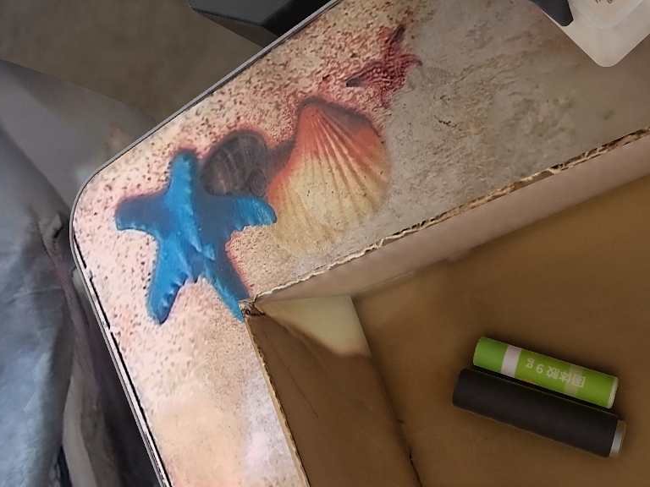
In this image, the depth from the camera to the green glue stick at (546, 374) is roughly thirty centimetres.
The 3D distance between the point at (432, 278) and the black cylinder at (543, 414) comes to nine centimetres.
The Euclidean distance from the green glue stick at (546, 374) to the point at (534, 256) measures six centimetres.
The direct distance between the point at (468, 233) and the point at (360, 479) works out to twelve centimetres.
